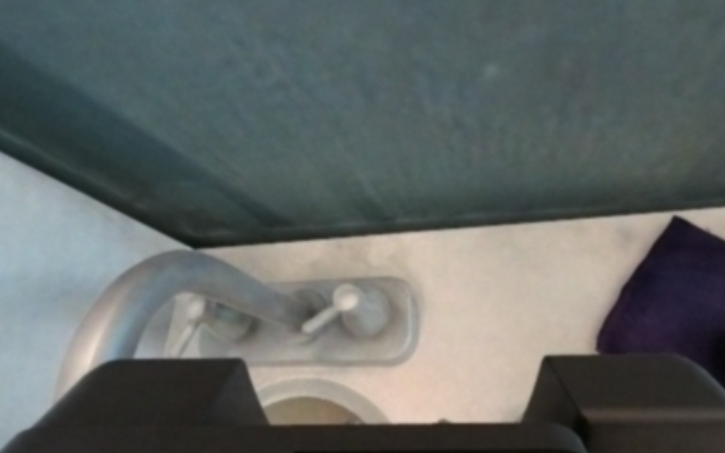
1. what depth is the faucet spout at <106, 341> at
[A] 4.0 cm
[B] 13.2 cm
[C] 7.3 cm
B
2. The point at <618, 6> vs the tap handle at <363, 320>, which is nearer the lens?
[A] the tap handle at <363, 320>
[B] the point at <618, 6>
B
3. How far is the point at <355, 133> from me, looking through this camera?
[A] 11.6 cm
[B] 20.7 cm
B
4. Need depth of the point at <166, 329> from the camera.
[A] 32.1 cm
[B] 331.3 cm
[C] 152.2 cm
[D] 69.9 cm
A
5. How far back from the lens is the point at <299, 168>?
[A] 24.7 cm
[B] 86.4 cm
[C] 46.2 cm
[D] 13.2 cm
A
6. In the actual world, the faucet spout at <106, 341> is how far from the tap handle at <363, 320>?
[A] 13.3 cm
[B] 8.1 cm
A
